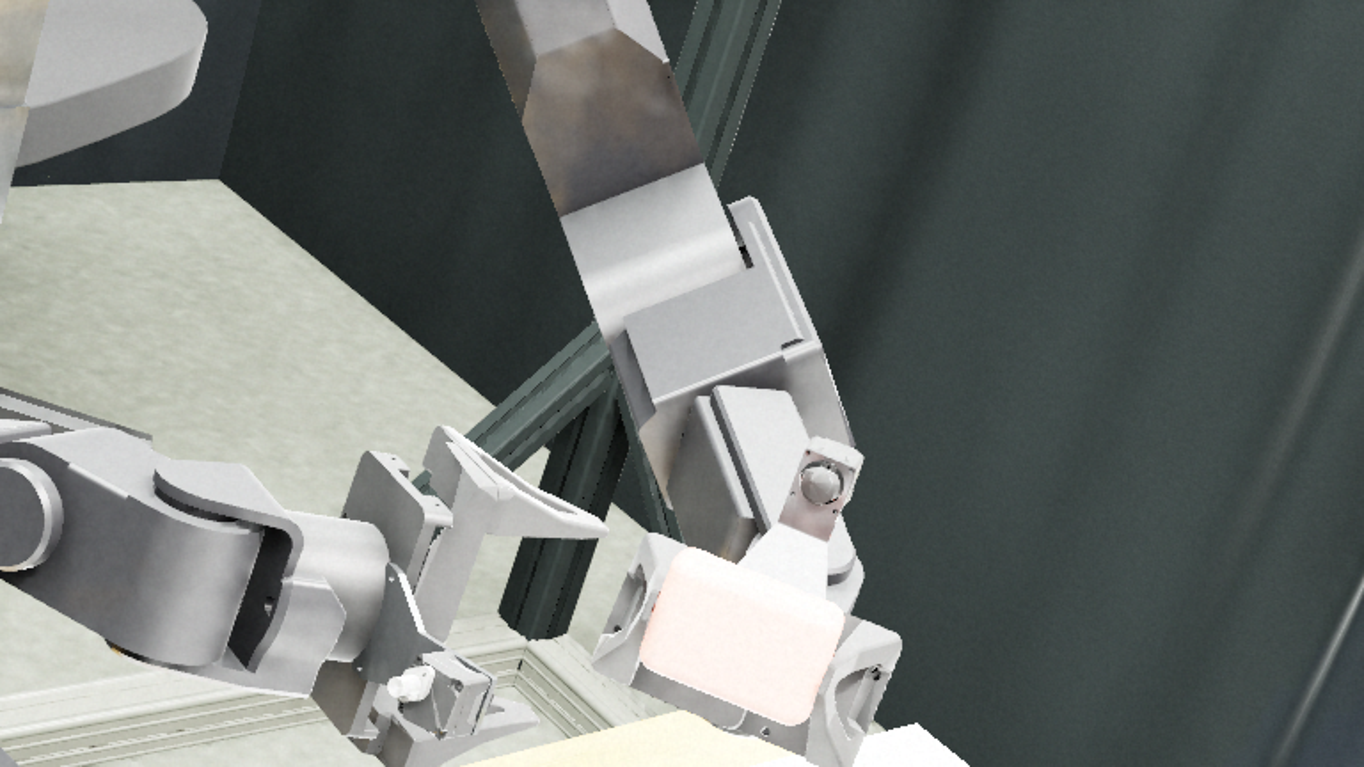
What gripper opening do I need for the soap bar at (x=771, y=652)? Report lengths in meters. Just the number.

0.08

